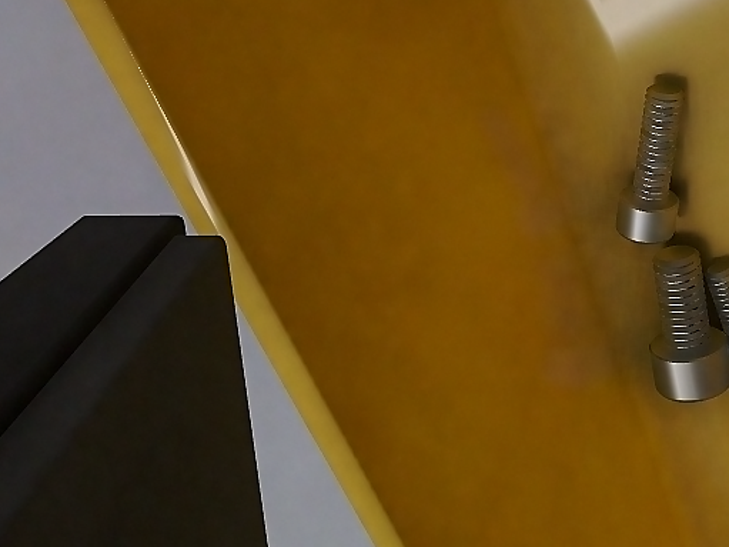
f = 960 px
Input: To get my fingers lined up with the silver screw at (692,343), which way and how far do I move sideways (inches)? No need to be exact. Format: JSON Count right as positive.
Output: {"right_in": 1}
Input: I need the approach-axis distance from the fingertips to the silver screw at (692,343). In inches, please. No need to be exact. Format: JSON
Output: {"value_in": 3}
Input: How far ahead of the fingertips, in the direction they point, is the screw at (645,217) (inches)? No need to be exact. Format: JSON
Output: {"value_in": 3}
Input: can u tell if pixel (187,117) is left or right of gripper
Format: JSON
Output: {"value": "left"}
